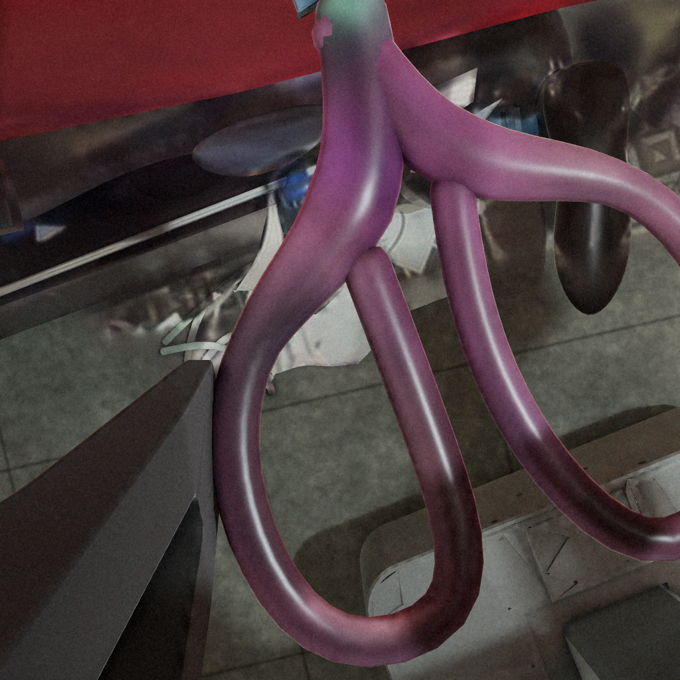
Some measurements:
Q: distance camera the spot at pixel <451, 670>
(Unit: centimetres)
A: I'd say 85.4 cm.
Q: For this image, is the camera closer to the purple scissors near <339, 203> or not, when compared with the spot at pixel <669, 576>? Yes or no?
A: yes
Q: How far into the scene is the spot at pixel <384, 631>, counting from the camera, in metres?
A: Looks like 0.084 m.
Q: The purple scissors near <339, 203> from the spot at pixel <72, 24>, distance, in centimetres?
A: Straight line: 17.1 cm.
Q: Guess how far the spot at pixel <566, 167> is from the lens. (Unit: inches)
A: 3.3 in, roughly.
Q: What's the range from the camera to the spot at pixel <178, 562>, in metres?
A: I'd say 0.076 m.
